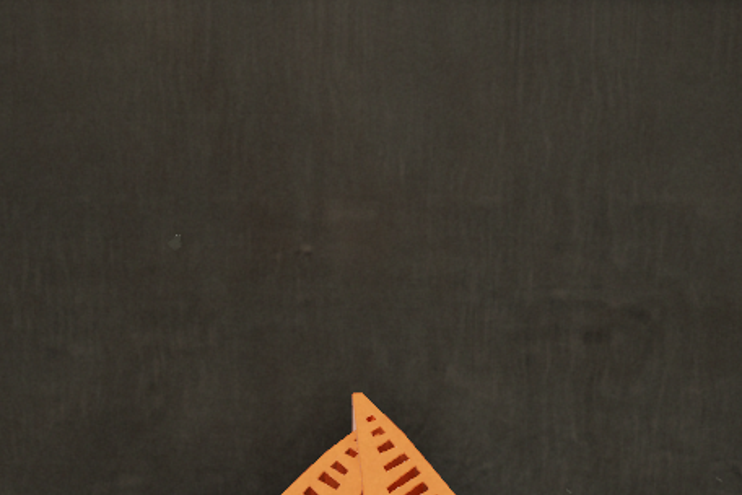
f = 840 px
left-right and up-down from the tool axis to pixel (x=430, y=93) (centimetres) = right by 1.3, up by 4.9
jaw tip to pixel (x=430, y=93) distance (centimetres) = 6.6
